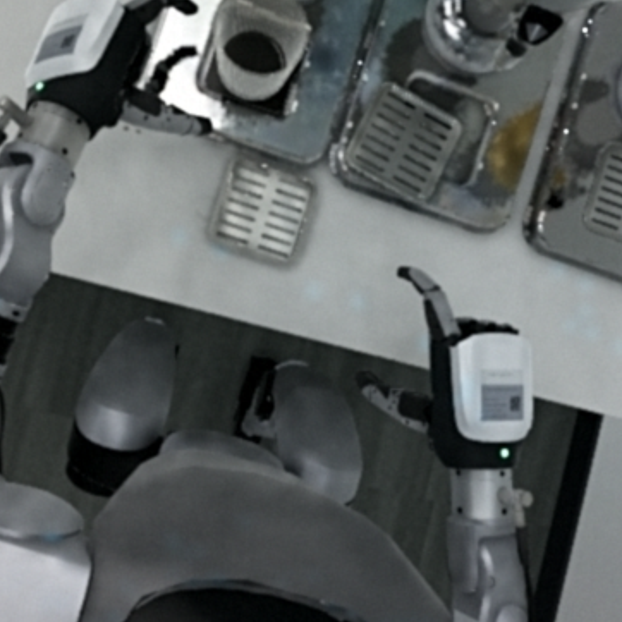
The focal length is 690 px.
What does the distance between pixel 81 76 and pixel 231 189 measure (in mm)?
225

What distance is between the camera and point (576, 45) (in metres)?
0.79

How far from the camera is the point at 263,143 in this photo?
715mm

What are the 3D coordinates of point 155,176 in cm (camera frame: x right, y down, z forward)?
(-16.4, -14.2, 72.0)

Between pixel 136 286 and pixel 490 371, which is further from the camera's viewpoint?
pixel 136 286

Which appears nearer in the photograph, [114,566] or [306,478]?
[114,566]

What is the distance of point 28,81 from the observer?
22.15 inches

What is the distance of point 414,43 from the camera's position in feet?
2.43

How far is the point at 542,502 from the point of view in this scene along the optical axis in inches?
61.23

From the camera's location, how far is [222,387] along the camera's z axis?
143.6 centimetres

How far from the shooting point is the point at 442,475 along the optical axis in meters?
1.52

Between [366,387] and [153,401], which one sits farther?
[153,401]

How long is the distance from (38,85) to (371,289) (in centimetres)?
39.1

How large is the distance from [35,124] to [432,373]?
0.38 metres

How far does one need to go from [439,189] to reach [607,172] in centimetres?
20.0

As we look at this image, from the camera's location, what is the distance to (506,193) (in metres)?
0.76

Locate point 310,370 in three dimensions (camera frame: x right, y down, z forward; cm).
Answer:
(-0.2, 8.3, 96.9)
